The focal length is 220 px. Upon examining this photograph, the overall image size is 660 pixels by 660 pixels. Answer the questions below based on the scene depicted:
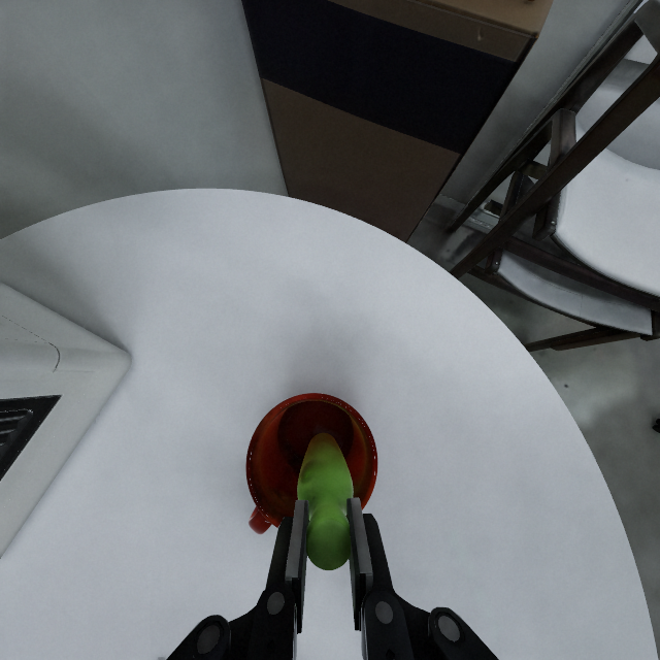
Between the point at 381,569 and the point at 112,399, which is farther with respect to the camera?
the point at 112,399

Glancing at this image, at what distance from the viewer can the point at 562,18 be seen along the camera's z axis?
0.515 meters

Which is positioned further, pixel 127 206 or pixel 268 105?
pixel 268 105

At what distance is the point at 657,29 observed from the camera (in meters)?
0.318

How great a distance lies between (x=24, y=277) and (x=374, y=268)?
42.6cm

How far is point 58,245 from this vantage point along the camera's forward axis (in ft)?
0.893

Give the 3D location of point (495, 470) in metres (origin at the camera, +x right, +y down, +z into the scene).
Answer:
(0.169, 0.143, 0.221)

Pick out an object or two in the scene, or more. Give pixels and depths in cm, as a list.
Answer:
- chair (615, 212): 51.1 cm
- green toy (329, 486): 12.1 cm

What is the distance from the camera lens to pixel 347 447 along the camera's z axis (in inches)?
8.75

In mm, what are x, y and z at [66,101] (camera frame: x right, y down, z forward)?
(-389, -337, 321)

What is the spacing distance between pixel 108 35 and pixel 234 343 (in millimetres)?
517

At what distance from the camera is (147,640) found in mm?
195

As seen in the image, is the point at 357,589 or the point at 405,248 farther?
the point at 405,248

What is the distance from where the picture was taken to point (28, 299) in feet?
0.824

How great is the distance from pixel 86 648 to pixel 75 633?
1.5 cm

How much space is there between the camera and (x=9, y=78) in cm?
27.4

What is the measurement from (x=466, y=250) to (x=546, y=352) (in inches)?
23.28

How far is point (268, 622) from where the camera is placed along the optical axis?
0.065 metres
